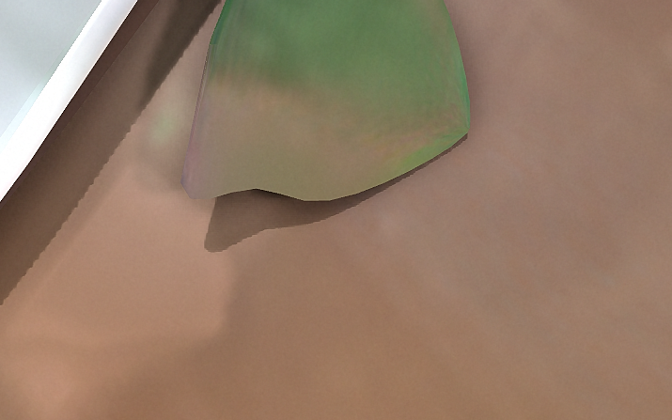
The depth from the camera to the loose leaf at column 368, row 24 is 74 mm.
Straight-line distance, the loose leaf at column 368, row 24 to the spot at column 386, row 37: 4 mm.
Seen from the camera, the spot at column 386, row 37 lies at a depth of 75 mm.
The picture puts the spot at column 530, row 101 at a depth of 82 mm.
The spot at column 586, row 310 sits 83 mm from the camera.
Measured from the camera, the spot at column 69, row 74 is 77 mm away.
